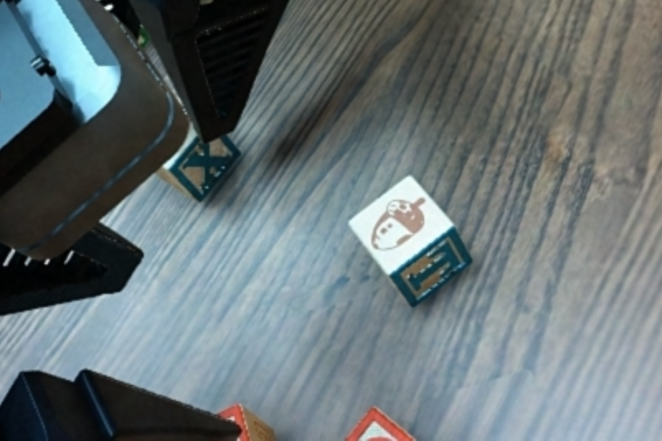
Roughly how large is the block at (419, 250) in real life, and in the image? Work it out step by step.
True size ≈ 4.1 cm
Endpoints: (379, 198), (445, 283)
Size in pixels = sqrt((445 - 379)^2 + (283 - 198)^2) = 108 px
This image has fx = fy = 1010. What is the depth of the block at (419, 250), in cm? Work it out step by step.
Depth = focal length * true size / size in pixels = 1010 * 4.1 / 108 = 38.3 cm
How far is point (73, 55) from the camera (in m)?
0.183
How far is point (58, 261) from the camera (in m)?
0.291
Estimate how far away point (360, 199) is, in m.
0.417
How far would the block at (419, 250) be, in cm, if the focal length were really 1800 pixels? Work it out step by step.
Depth = focal length * true size / size in pixels = 1800 * 4.1 / 108 = 68.3 cm
